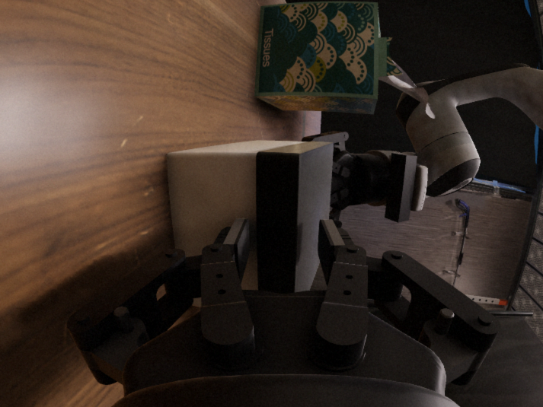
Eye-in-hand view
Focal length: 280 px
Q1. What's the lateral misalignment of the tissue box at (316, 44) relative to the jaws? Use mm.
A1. 33 mm right.

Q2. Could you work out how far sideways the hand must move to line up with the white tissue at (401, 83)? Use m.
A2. 0.121 m right.

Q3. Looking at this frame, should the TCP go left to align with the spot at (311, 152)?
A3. No.

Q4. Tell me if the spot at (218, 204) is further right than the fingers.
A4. No.

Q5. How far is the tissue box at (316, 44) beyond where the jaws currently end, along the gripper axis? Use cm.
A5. 14.8 cm.

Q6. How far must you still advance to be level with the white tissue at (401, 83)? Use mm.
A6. 140 mm.

